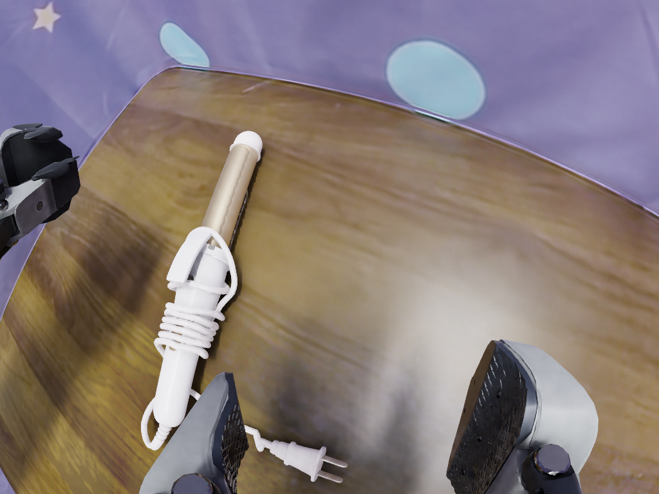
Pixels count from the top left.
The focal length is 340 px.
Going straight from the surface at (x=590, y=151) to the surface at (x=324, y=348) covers 10.4 inches.
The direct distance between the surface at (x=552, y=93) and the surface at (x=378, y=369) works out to 9.2 inches.
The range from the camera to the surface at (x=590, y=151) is 8.5 inches.
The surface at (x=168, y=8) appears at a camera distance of 11.3 inches.
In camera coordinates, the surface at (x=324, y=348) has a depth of 9.0 inches.
